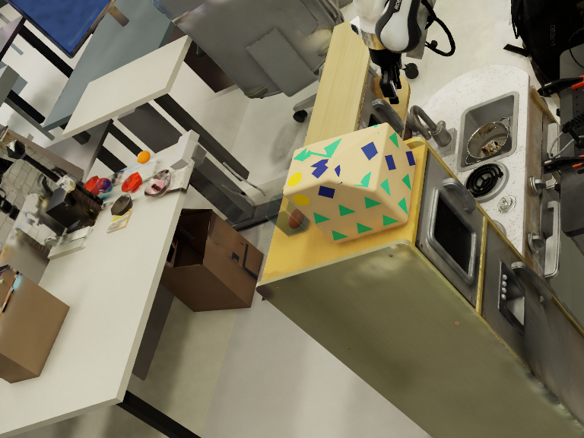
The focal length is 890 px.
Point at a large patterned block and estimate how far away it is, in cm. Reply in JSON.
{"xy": [334, 189], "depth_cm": 166.0}
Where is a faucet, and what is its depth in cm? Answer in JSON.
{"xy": [433, 126], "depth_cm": 247.8}
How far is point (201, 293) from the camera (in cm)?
361.9
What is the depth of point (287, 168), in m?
4.066
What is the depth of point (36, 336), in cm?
303.8
